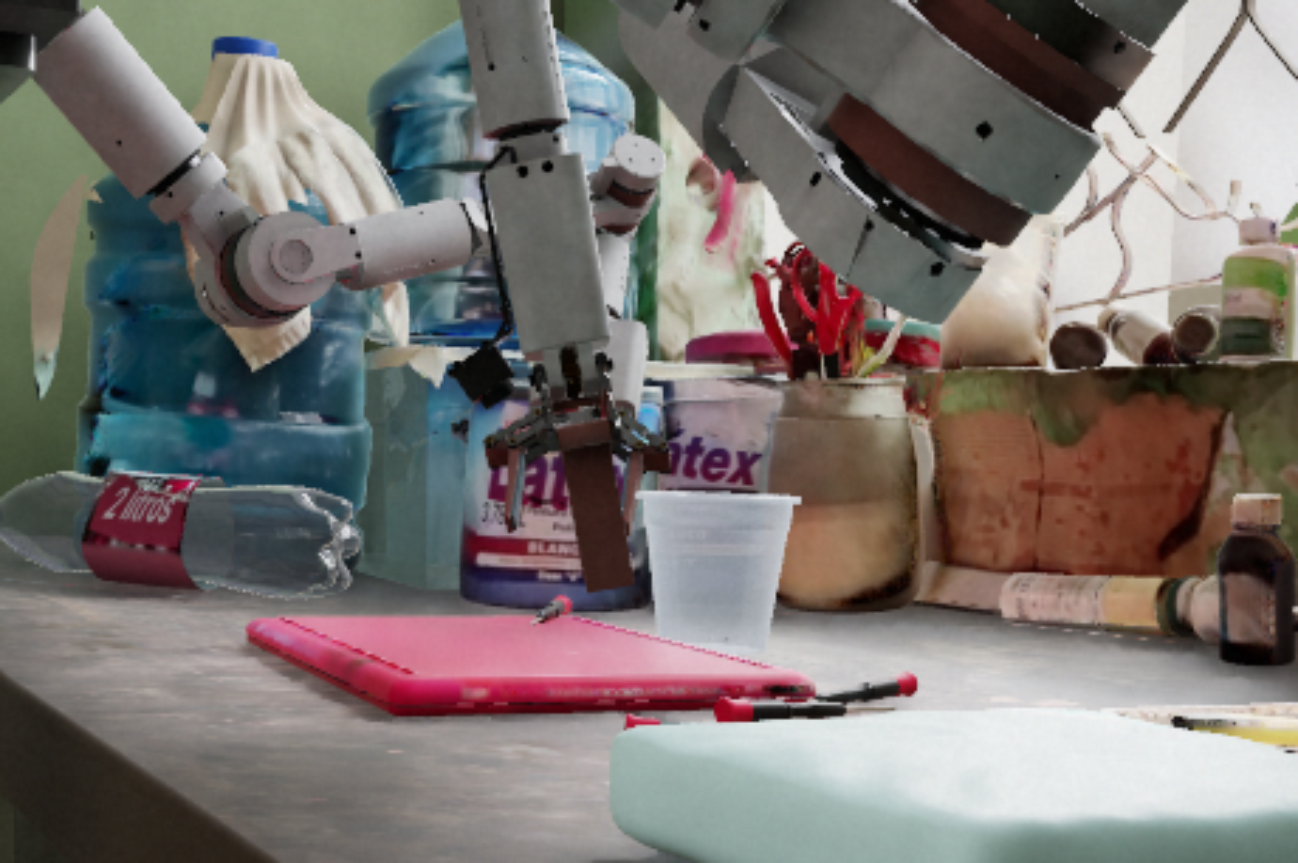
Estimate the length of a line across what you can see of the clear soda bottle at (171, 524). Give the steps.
True size ~ 9.3 cm
Opposite edges: (167, 586), (176, 474)
Size in the image = sqrt((176 - 167)**2 + (586 - 474)**2) = 112 px
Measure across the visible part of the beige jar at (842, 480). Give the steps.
True size ~ 19.6 cm
Opposite edges: (836, 381), (851, 614)
Size in the image = sqrt((851 - 836)**2 + (614 - 381)**2) = 233 px
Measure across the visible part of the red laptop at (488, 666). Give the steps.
True size ~ 28.4 cm
Opposite edges: (296, 666), (781, 666)
Size in the image = 781 - 296 = 485 px
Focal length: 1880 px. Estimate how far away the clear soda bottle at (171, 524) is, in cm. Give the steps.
Depth = focal length * true size / size in the image = 1880 * 9.3 / 112 = 156.1 cm
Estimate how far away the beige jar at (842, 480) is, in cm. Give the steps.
Depth = focal length * true size / size in the image = 1880 * 19.6 / 233 = 158.1 cm
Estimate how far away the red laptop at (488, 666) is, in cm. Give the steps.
Depth = focal length * true size / size in the image = 1880 * 28.4 / 485 = 110.1 cm
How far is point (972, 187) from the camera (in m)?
0.55
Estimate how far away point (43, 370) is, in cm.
172.1
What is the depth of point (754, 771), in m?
0.57
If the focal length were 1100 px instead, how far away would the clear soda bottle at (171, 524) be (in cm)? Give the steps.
Depth = focal length * true size / size in the image = 1100 * 9.3 / 112 = 91.3 cm
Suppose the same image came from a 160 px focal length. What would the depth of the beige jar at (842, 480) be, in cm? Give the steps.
Depth = focal length * true size / size in the image = 160 * 19.6 / 233 = 13.5 cm
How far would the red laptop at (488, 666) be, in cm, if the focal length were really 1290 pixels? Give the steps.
Depth = focal length * true size / size in the image = 1290 * 28.4 / 485 = 75.5 cm
